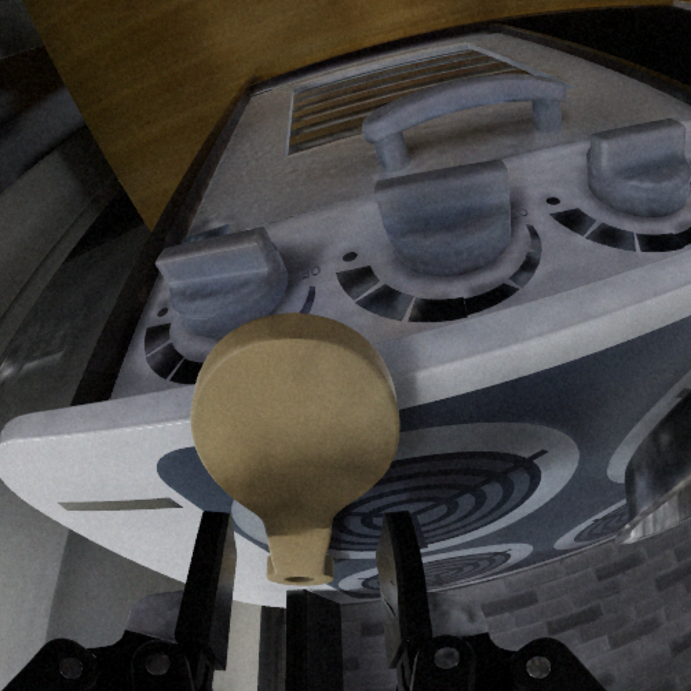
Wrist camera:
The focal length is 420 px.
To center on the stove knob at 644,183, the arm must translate right.
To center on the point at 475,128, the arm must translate right.
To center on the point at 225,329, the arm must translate left.
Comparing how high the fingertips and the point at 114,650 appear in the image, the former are higher.
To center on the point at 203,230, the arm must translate left.
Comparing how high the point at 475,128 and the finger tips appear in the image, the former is higher.
